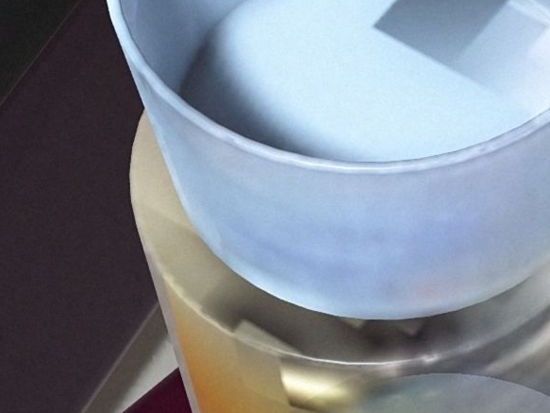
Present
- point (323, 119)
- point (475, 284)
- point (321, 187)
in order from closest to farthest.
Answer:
point (321, 187) < point (475, 284) < point (323, 119)

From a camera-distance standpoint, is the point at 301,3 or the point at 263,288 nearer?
the point at 263,288

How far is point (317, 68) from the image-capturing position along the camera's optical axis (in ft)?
1.416

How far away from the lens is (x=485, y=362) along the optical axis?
406mm

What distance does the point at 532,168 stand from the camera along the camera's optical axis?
0.378 metres

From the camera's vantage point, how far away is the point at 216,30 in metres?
0.437

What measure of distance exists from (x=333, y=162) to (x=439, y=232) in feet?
0.079

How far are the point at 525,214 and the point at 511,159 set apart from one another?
19 millimetres

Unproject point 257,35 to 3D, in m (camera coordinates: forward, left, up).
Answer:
(0.436, 0.003, 0.028)

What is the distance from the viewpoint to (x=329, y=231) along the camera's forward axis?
38.3 cm

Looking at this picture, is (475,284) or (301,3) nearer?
(475,284)

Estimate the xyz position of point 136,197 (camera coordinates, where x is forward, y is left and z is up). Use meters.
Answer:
(0.423, 0.022, 0.001)

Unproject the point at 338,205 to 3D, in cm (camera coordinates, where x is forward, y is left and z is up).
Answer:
(37.6, -0.9, 0.0)

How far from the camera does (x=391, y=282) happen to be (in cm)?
39.4

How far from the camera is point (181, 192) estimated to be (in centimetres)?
40.9

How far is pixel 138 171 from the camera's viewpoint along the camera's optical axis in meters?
0.426

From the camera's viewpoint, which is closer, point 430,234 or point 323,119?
point 430,234

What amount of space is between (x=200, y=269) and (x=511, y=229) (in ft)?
0.174

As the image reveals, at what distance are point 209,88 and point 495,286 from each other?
6.1cm

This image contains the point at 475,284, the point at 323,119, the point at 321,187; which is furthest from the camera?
the point at 323,119

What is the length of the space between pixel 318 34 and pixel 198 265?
0.047 m

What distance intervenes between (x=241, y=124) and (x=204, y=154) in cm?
4.5

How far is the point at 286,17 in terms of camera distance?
0.438 m
